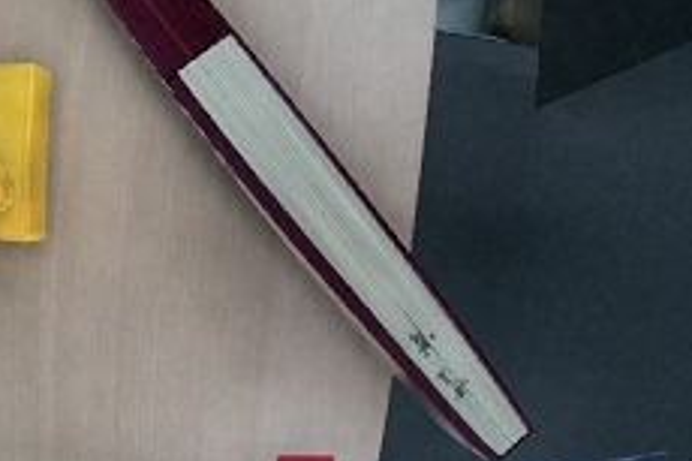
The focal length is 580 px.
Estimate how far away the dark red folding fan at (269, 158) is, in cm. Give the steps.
Physical size ≈ 3.3 cm
Opposite edges: (238, 183), (311, 126)
Size in pixels = √((311 − 238)² + (183 − 126)²) = 93 px
Depth = focal length × physical size / size in pixels = 580 × 3.3 / 93 = 20.6 cm
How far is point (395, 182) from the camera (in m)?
0.227
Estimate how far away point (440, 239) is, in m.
0.746
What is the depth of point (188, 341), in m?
0.227
